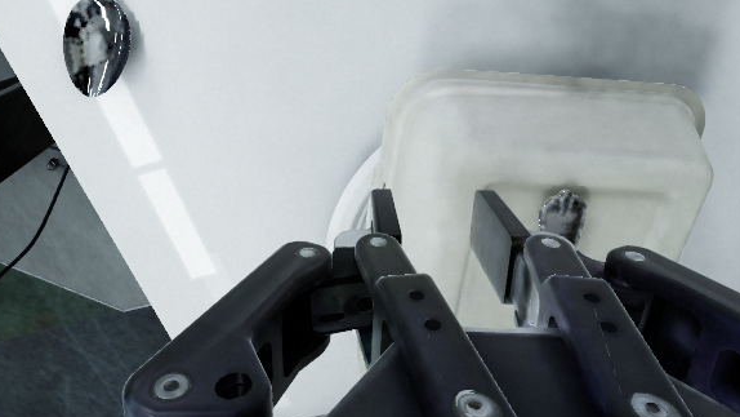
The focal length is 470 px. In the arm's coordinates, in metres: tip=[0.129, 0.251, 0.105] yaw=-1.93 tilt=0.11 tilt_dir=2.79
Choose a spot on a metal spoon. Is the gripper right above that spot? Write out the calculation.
Metal spoon: pixel (93, 69)
Spot straight below the gripper: (407, 148)
Gap right in the image ≈ -0.170 m
Gap up in the image ≈ 0.023 m
Image right, in the arm's axes = (cos(yaw), sin(yaw)) = (cos(-1.93), sin(-1.93)) = (-0.352, -0.936)
Image up, in the arm's axes = (-sin(yaw), cos(yaw)) = (0.936, -0.352)
Move = gap right * image right + gap up * image up = -0.170 * (-0.352, -0.936) + 0.023 * (0.936, -0.352) = (0.081, 0.151) m
New position = tip + move = (0.129, 0.251) + (0.081, 0.151) = (0.210, 0.402) m
Length of the move = sqrt(0.081^2 + 0.151^2) = 0.171 m
Lined up (within 0.02 m)? 0.171 >= 0.02, so no
